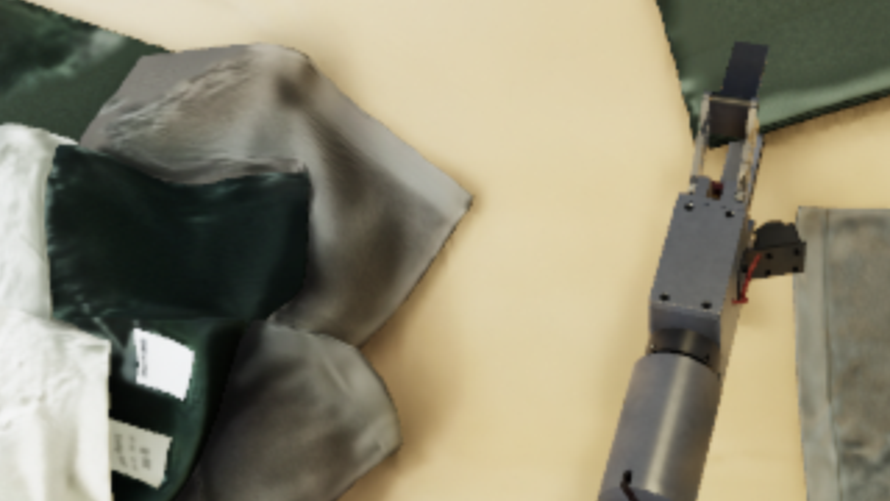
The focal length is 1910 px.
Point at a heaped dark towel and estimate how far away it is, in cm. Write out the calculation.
Position in the image: (101, 229)
Edge pixels: (44, 231), (308, 252)
Span in pixels = √((308 - 44)² + (252 - 231)²) = 265 px
Actual span ≈ 17.2 cm
Depth = focal length × actual span / span in pixels = 1910 × 17.2 / 265 = 124.0 cm
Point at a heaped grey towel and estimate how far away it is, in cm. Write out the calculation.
Position in the image: (404, 199)
Edge pixels: (138, 61), (411, 293)
Span in pixels = √((411 - 138)² + (293 - 61)²) = 358 px
Actual span ≈ 24.9 cm
Depth = focal length × actual span / span in pixels = 1910 × 24.9 / 358 = 132.8 cm
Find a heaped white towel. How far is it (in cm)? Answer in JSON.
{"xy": [37, 446], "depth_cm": 116.2}
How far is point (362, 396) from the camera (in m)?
1.220
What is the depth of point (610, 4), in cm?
129.0
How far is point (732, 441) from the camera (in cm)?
120.3
